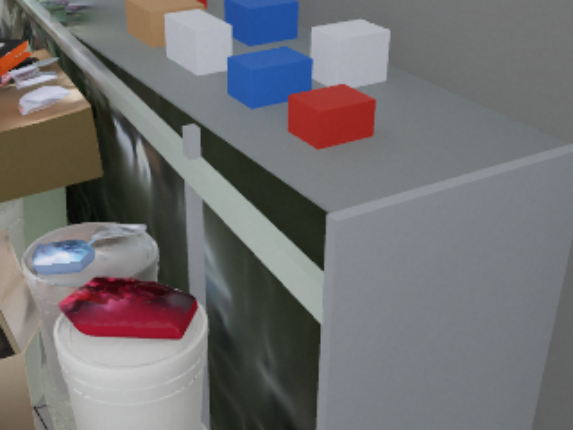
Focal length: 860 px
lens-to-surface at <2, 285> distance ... 6 feet
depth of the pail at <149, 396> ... 6 feet
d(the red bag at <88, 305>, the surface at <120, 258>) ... 1 foot
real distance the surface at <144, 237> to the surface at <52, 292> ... 1 foot
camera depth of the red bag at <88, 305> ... 6 feet
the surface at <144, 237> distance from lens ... 7 feet
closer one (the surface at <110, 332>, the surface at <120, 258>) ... the surface at <110, 332>
